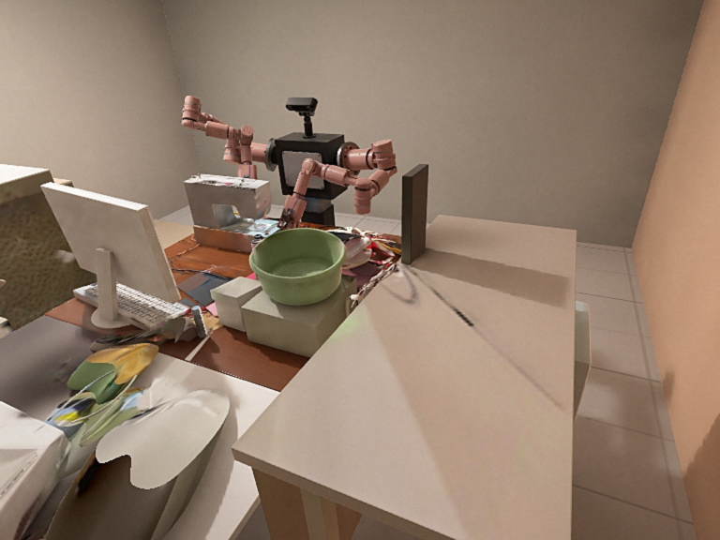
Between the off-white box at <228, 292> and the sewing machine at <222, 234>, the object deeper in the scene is the sewing machine.
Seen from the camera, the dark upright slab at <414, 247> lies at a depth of four feet.
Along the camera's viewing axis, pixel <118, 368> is four feet out.
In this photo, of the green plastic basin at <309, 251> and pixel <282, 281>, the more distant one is the green plastic basin at <309, 251>.
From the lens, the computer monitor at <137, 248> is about four feet away.
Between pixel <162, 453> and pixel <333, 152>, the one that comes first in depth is pixel <162, 453>.
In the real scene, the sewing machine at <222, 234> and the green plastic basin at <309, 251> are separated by two feet, point to point.
